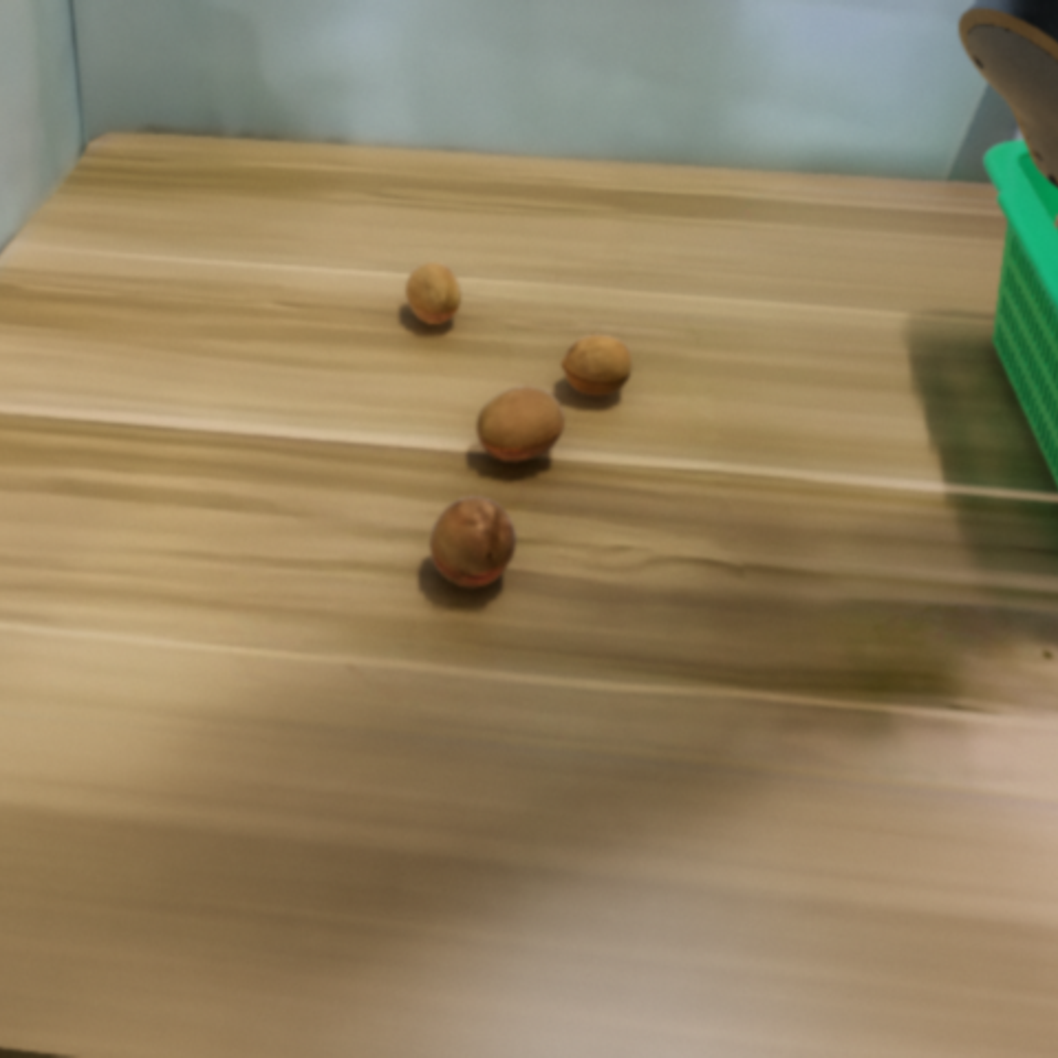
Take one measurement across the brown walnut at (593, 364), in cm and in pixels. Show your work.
Actual size ≈ 3.5 cm
Edge pixels: (562, 364), (632, 364)
Size in pixels = 632 - 562 = 70 px
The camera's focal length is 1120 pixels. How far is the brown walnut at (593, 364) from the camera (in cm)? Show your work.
Depth = focal length * actual size / size in pixels = 1120 * 3.5 / 70 = 56.0 cm
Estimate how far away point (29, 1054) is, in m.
0.349
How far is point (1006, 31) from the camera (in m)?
0.322
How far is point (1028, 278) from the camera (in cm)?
55.9
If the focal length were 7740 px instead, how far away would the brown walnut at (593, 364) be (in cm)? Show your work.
Depth = focal length * actual size / size in pixels = 7740 * 3.5 / 70 = 387.0 cm
